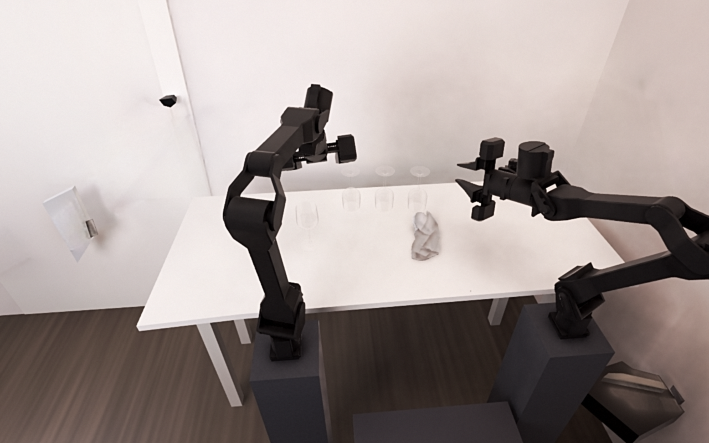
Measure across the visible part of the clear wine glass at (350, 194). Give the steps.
Real span ≈ 13.7 cm
Edges: (350, 166), (351, 211)
Span in the image = √((351 - 350)² + (211 - 166)²) = 45 px
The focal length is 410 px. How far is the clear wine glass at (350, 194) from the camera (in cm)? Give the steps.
Distance from the camera = focal length × real span / span in the image = 410 × 13.7 / 45 = 124.8 cm
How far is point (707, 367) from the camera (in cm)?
102.1
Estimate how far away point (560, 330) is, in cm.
88.5
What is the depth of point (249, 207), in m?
0.61
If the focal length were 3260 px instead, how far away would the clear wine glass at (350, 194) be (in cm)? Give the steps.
Distance from the camera = focal length × real span / span in the image = 3260 × 13.7 / 45 = 992.5 cm
